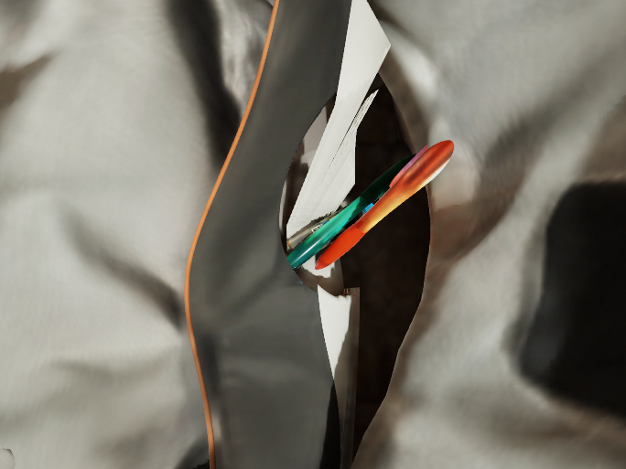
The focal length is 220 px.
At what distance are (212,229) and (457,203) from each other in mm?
115

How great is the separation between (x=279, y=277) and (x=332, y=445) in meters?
0.075

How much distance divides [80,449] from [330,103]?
0.244 m

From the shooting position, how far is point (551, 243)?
0.235 ft

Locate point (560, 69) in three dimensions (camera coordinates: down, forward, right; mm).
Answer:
(-51, 75, 77)

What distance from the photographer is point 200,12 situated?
6.7cm

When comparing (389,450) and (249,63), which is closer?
(389,450)

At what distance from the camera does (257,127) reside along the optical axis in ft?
0.309

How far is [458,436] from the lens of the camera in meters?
0.060

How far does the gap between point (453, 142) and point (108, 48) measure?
12.7cm

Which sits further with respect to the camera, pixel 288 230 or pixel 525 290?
pixel 288 230

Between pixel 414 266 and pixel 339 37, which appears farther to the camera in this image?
pixel 414 266

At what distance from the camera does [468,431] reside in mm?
60

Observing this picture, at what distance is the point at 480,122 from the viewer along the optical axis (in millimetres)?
94

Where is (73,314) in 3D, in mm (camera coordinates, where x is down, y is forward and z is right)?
(31, 79, -92)

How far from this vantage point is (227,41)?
7.7 cm

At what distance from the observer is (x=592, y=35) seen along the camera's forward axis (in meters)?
0.068
